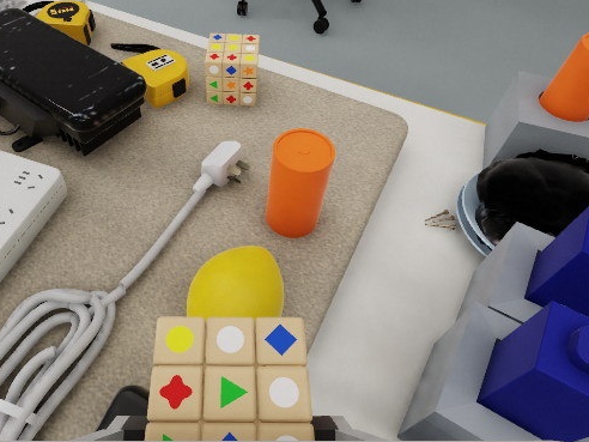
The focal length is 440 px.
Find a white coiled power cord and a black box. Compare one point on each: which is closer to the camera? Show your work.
White coiled power cord: pixel (7, 409), depth ≈ 28.2 cm
Black box: pixel (5, 71), depth ≈ 44.1 cm
Compare the depths: 28.2 < 44.1
Closer to the camera: white coiled power cord
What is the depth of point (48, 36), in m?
0.478
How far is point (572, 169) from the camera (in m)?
0.434
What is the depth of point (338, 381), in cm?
36.6
